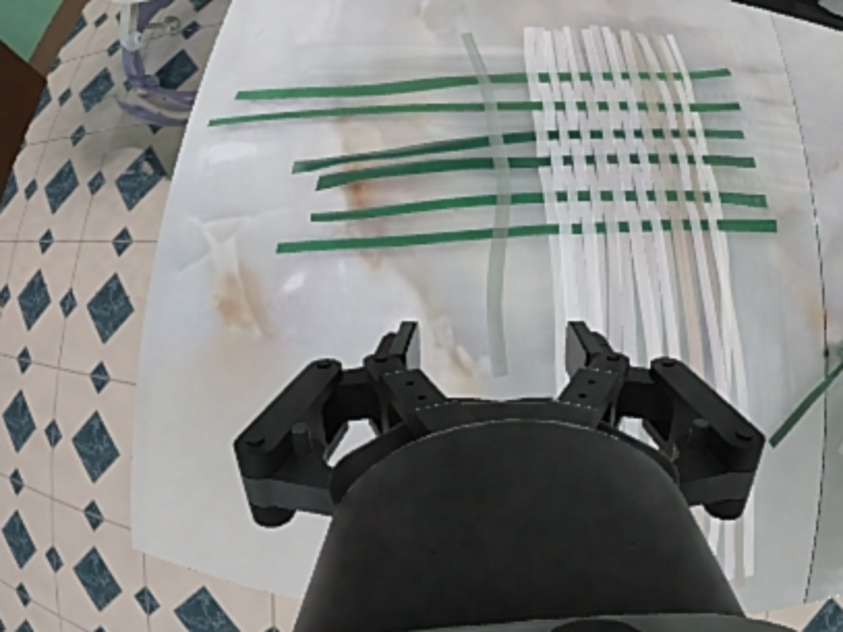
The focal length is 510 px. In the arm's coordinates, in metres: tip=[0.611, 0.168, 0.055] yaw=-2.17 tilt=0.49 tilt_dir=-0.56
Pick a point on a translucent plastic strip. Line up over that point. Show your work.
Translucent plastic strip: at (496, 353)
Spot straight below the gripper: (491, 363)
Error right in the picture ≈ 0.003 m
Error up in the picture ≈ 0.007 m
Picture right, in the arm's axes = (cos(yaw), sin(yaw)) = (cos(-2.17), sin(-2.17)) = (-0.564, -0.826)
Picture up, in the arm's axes = (-sin(yaw), cos(yaw)) = (0.826, -0.564)
Move = error right * picture right + error up * picture up = 0.003 * (-0.564, -0.826) + 0.007 * (0.826, -0.564) = (0.004, -0.006) m
Goal = tip + move = (0.611, 0.168) + (0.004, -0.006) = (0.615, 0.162) m
Distance to move = sqrt(0.004^2 + (-0.006)^2) = 0.007 m
Lined up before the move (within 0.02 m)? 0.007 < 0.02, so yes
